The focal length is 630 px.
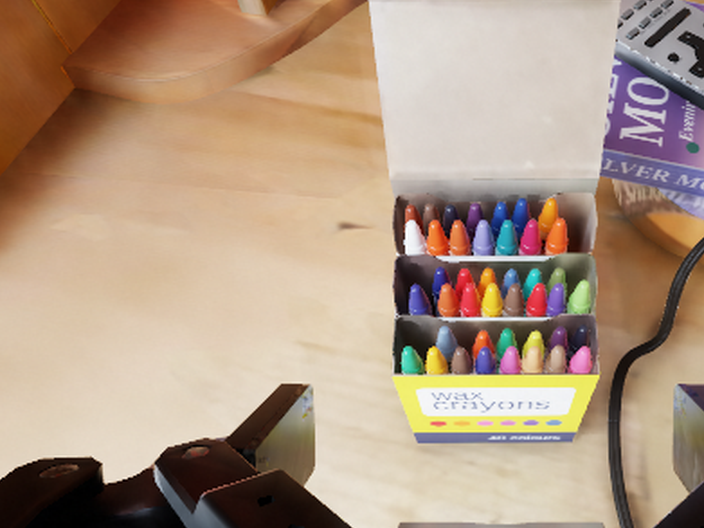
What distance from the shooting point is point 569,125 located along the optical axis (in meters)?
0.20

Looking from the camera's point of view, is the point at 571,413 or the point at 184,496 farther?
the point at 571,413

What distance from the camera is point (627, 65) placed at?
28.4cm

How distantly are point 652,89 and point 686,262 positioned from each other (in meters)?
0.09

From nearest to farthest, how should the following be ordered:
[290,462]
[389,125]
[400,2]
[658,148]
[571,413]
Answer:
1. [290,462]
2. [400,2]
3. [389,125]
4. [571,413]
5. [658,148]

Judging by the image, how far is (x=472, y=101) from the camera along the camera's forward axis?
0.20 m

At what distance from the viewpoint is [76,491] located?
106 millimetres

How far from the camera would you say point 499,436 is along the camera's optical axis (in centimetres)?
27.4

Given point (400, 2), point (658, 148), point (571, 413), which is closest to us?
point (400, 2)

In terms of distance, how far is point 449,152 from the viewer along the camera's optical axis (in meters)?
0.21

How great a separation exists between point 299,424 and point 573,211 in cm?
13.3

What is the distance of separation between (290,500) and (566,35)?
0.503 ft

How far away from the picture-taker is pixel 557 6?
0.572ft

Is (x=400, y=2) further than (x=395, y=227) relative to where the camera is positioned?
No

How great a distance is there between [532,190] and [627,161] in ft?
0.27

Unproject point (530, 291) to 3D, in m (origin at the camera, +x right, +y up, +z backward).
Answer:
(0.063, -0.010, -0.217)

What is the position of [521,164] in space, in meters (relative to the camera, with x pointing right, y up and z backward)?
(0.058, 0.034, -0.210)

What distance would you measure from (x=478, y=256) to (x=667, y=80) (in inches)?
5.52

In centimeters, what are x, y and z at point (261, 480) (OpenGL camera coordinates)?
(-1.1, -3.0, -9.3)

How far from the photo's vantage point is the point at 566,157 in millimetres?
205

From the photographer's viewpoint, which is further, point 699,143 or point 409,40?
point 699,143

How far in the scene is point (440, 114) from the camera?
0.20 metres

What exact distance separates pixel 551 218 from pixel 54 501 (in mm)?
168
